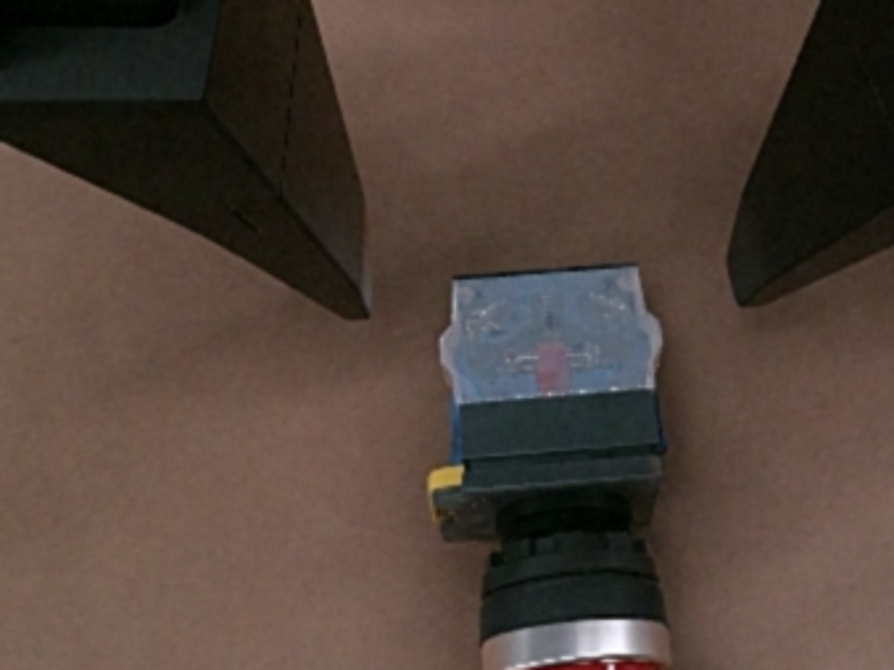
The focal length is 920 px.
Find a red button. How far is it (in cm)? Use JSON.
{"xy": [573, 578], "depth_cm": 13.4}
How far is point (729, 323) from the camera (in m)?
0.190
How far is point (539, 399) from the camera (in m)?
0.149
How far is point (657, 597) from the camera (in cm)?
14.0
